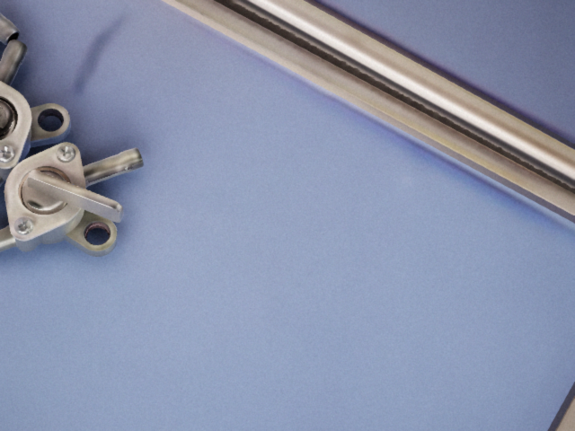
* **depth of the fuel tap located at 57,187:** 482 millimeters
* **camera range to point 369,347:** 494 millimeters
* **point 209,349 distance to camera:** 491 millimeters
